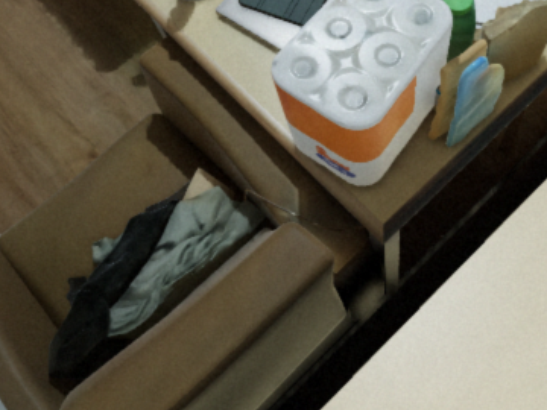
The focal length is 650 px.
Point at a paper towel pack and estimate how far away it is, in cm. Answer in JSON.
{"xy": [362, 88], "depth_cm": 110.5}
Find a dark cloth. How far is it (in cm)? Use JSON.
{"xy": [122, 266], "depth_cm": 146.1}
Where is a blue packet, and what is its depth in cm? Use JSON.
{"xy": [483, 81], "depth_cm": 122.6}
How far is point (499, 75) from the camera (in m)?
1.256
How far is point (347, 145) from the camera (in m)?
1.148
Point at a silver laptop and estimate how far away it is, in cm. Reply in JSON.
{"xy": [262, 26], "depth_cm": 150.2}
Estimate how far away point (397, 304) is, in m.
1.994
